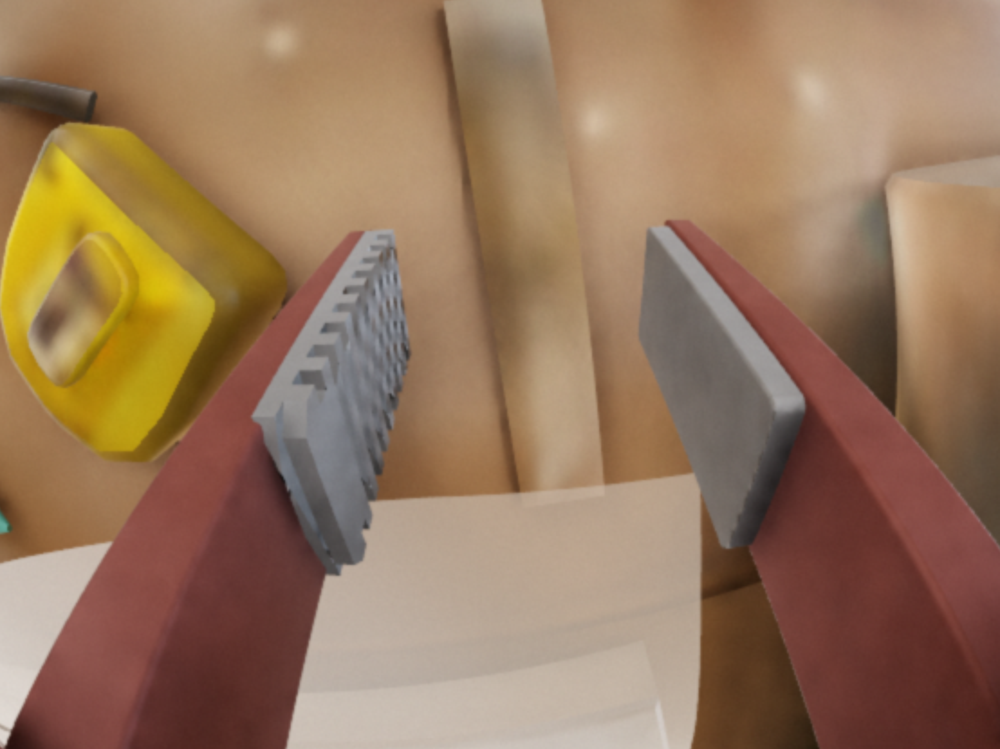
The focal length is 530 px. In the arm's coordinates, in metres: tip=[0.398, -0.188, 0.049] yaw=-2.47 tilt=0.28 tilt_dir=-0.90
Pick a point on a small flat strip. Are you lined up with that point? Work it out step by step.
Small flat strip: pixel (551, 264)
Going straight down, the gripper lands at: (518, 267)
Gap right in the image ≈ 0.006 m
Gap up in the image ≈ 0.000 m
Image right, in the arm's axes = (cos(yaw), sin(yaw)) = (cos(-2.47), sin(-2.47)) = (-0.783, -0.622)
Image up, in the arm's axes = (-sin(yaw), cos(yaw)) = (0.622, -0.783)
Move = gap right * image right + gap up * image up = 0.006 * (-0.783, -0.622) + 0.000 * (0.622, -0.783) = (-0.005, -0.004) m
New position = tip + move = (0.398, -0.188) + (-0.005, -0.004) = (0.393, -0.192) m
Length of the move = sqrt((-0.005)^2 + (-0.004)^2) = 0.006 m
Lined up (within 0.02 m)? 0.006 < 0.02, so yes
